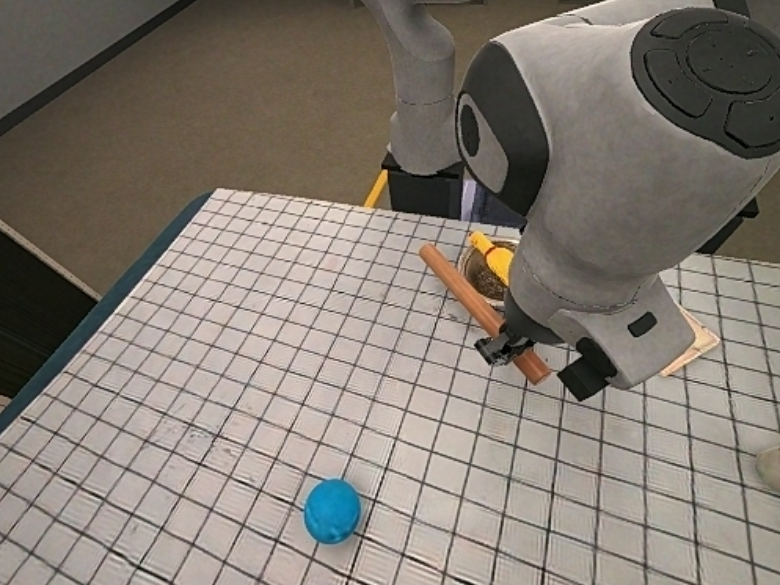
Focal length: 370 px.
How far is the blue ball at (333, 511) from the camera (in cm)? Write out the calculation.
Physical size ≈ 6.0 cm
Edge pixels: (304, 511), (360, 511)
Apparent size = 360 − 304 = 56 px
Distance from the camera = focal length × physical size ÷ apparent size = 370 × 6.0 ÷ 56 = 39.6 cm
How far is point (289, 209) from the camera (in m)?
0.76
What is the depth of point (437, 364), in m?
0.53
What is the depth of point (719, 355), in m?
0.49
